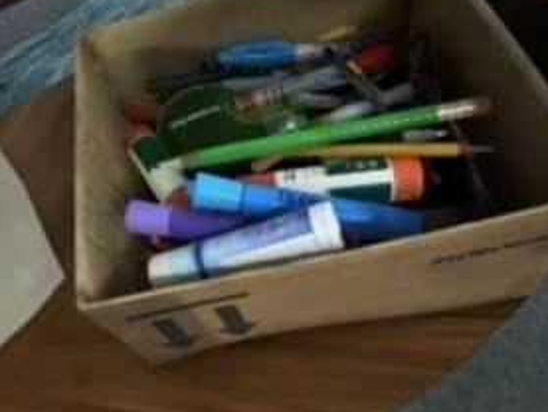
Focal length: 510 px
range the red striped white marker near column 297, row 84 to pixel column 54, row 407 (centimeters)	26
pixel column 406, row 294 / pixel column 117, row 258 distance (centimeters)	16
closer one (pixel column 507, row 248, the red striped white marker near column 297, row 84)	pixel column 507, row 248
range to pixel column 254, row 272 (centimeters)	22
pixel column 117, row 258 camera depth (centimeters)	27
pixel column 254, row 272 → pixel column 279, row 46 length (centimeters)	19
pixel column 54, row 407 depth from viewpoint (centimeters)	30
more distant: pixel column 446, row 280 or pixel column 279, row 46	pixel column 279, row 46
